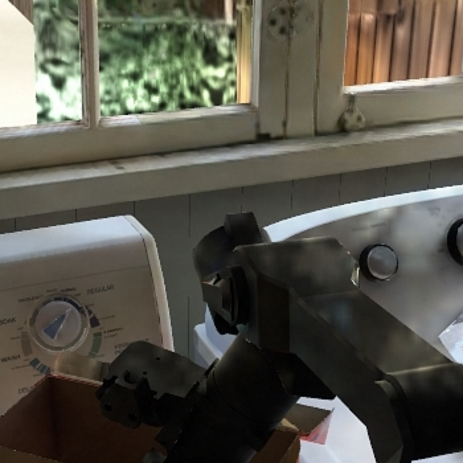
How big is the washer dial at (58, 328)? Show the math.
Real size ≈ 5.2 cm
Opposite edges: (58, 300), (58, 346)
Size in the image = 346 - 300 = 46 px
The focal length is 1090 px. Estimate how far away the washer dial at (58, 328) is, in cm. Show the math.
Depth = focal length * real size / size in the image = 1090 * 5.2 / 46 = 123.2 cm
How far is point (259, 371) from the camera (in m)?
0.671
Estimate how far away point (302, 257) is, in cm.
62.5
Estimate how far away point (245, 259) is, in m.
0.623
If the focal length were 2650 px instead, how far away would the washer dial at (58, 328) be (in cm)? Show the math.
Depth = focal length * real size / size in the image = 2650 * 5.2 / 46 = 299.6 cm
